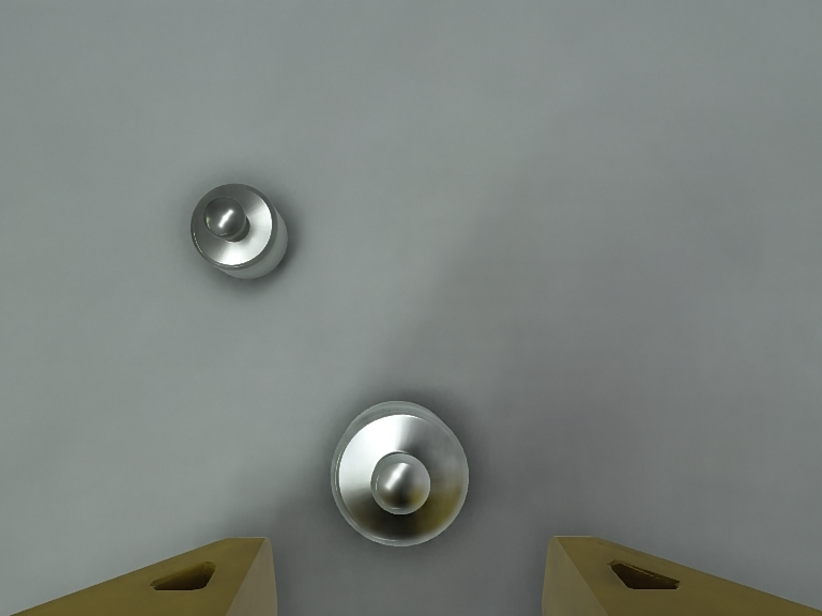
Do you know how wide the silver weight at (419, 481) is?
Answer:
The silver weight at (419, 481): about 20 millimetres.
